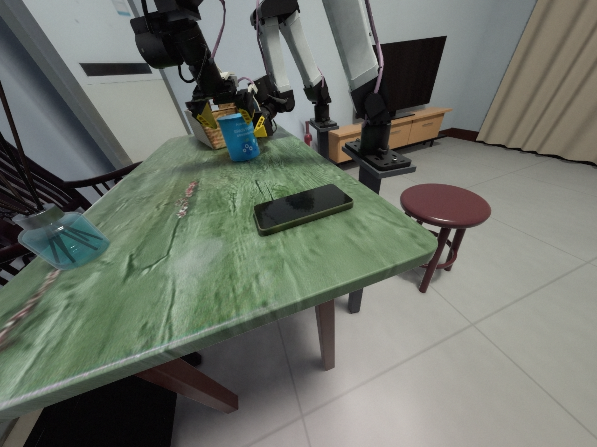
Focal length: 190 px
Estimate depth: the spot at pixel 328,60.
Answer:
170.8 cm
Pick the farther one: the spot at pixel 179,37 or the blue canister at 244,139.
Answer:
the blue canister at 244,139
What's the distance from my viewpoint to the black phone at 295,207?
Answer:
31.0 cm
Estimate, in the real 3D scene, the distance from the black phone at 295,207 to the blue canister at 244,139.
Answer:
35.4 cm
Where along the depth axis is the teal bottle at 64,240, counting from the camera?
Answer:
25.7 cm
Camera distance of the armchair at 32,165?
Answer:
86.2 cm
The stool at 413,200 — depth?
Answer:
81.6 cm
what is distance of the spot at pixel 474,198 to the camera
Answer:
77.7 cm
